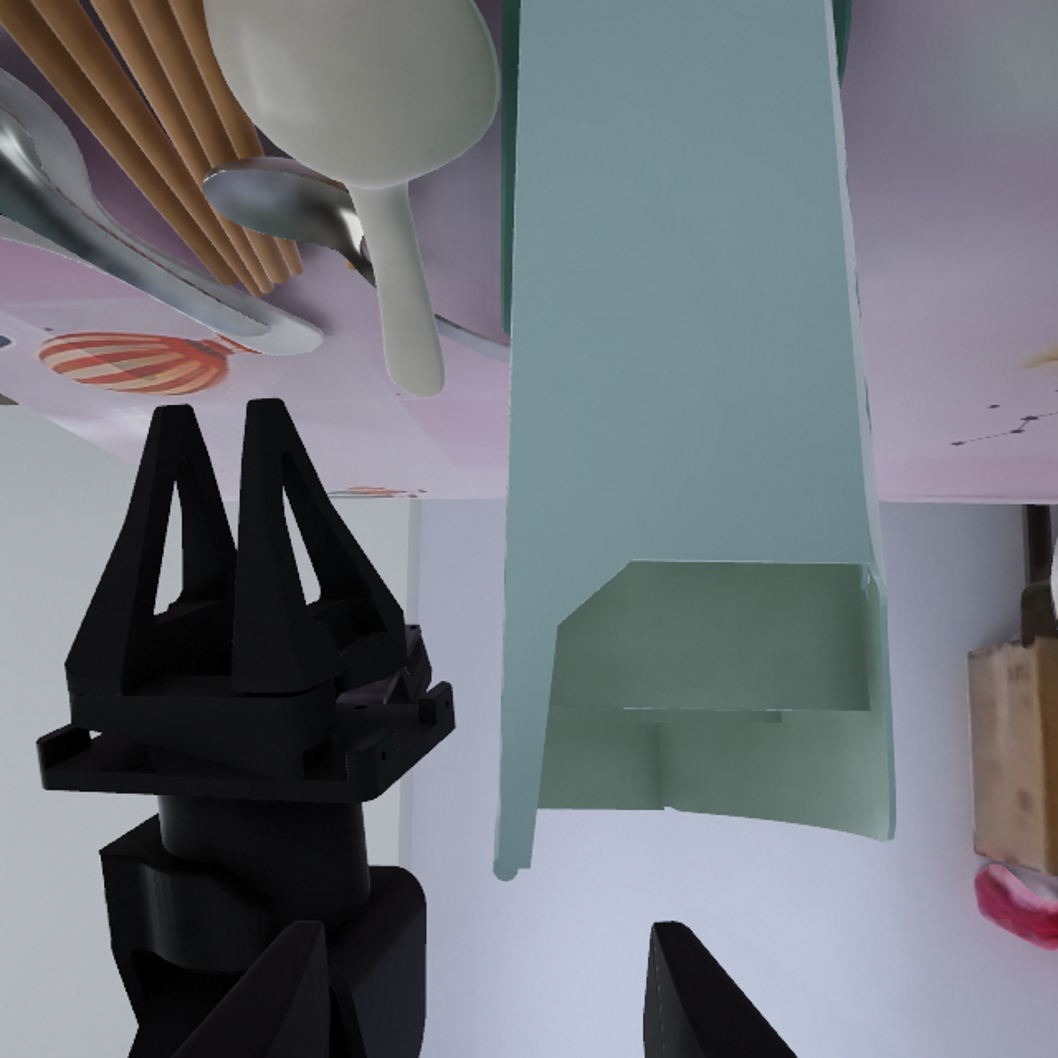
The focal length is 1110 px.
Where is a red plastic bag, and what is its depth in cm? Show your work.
Pixel: (1005, 903)
Endpoints: (1005, 930), (1030, 891)
Apparent span = √((1030 - 1005)² + (930 - 891)²) = 46 px
Real span ≈ 6.2 cm
Depth = focal length · real span / apparent span = 1110 · 6.2 / 46 = 149.6 cm
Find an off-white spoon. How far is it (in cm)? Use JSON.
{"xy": [382, 96], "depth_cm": 18.4}
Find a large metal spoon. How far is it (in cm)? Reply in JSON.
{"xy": [38, 199], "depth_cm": 25.3}
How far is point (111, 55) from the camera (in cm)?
21.3
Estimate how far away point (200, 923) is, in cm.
29.3
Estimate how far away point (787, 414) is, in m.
0.139
